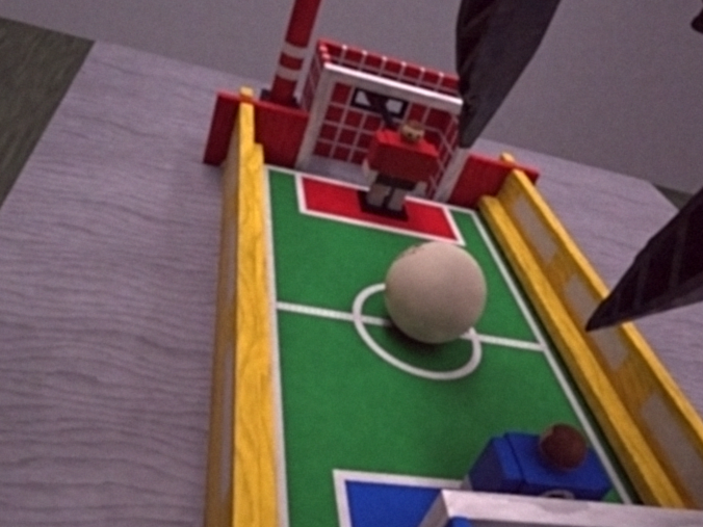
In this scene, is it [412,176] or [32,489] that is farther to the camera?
[412,176]

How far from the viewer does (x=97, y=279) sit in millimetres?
245

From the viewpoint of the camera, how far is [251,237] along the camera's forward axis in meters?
0.23

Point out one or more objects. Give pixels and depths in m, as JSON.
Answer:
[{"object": "side board", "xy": [255, 519], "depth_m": 0.142}, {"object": "red keeper", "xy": [390, 156], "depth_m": 0.317}, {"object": "striped red cylinder", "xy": [292, 41], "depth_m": 0.317}, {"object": "ping pong ball", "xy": [437, 286], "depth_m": 0.238}]

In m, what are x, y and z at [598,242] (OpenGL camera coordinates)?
(0.162, 0.014, -0.423)

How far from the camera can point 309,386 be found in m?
0.22

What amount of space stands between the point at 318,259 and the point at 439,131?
0.497 feet

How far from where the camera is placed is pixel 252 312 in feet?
0.64

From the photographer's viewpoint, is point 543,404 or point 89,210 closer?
point 543,404

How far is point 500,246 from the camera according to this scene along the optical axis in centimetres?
35.1

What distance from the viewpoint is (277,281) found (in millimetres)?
263

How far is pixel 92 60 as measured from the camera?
40.1 cm

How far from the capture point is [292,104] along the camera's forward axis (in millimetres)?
344

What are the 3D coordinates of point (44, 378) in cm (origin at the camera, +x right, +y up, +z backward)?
(-9.5, -3.6, -20.2)

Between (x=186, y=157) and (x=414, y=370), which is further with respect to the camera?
(x=186, y=157)

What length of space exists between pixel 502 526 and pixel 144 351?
0.461 feet

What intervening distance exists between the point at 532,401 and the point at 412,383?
0.05 m

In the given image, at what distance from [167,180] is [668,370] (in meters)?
0.27
